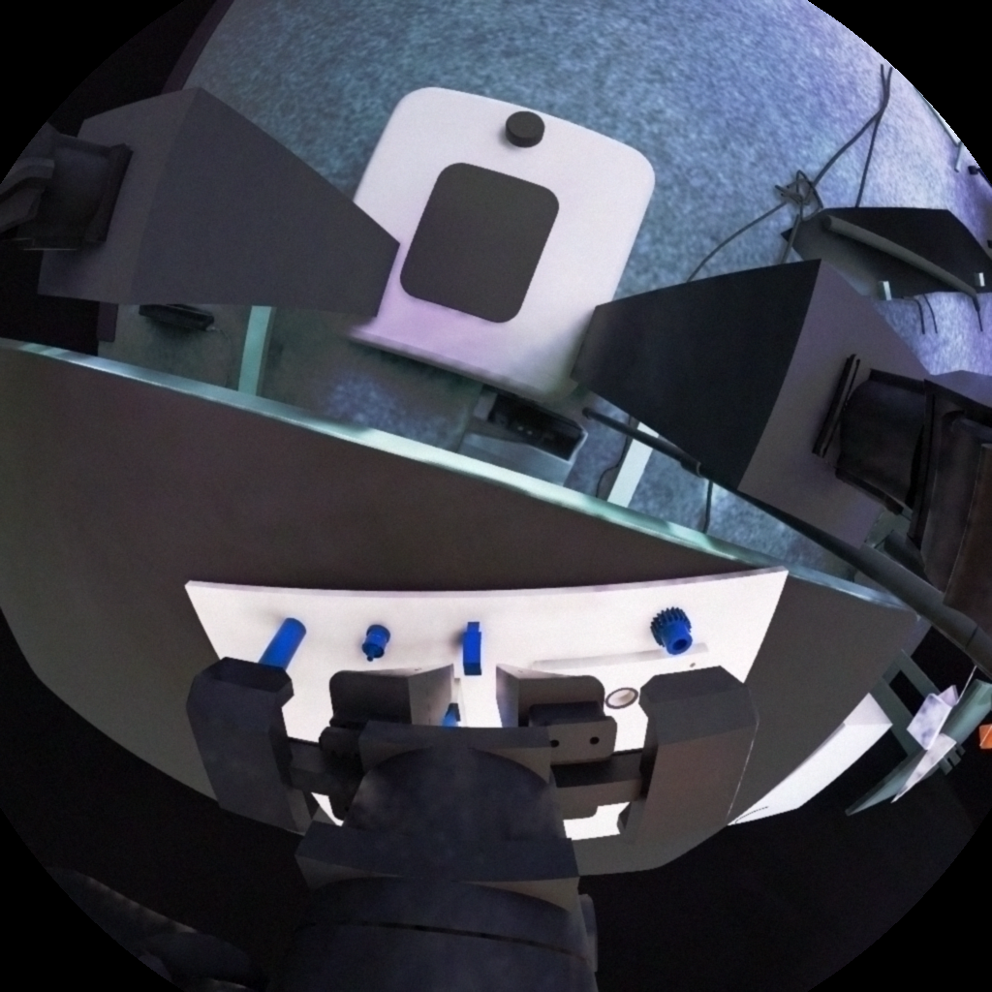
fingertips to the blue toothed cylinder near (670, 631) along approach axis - 0.5 cm
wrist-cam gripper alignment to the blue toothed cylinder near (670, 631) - Right 10.4 cm and up 1.5 cm
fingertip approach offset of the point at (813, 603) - 2.9 cm
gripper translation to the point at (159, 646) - Left 27.6 cm, down 4.1 cm and forward 5.2 cm
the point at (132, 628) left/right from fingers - Left 30.7 cm
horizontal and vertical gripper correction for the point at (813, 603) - Right 23.7 cm and up 1.1 cm
